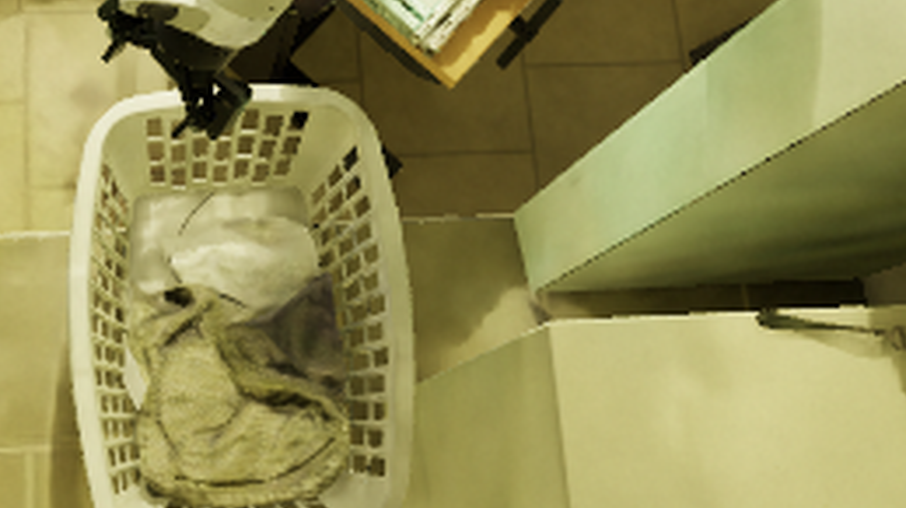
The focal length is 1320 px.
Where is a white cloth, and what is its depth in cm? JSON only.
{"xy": [267, 261], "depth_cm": 189.5}
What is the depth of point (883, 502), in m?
1.112
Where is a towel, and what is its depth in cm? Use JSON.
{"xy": [257, 429], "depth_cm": 179.0}
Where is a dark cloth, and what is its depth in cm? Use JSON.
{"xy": [288, 327], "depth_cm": 184.6}
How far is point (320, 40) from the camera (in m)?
2.468
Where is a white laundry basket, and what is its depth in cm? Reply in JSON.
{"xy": [141, 264], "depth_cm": 192.5}
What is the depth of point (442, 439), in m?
1.540
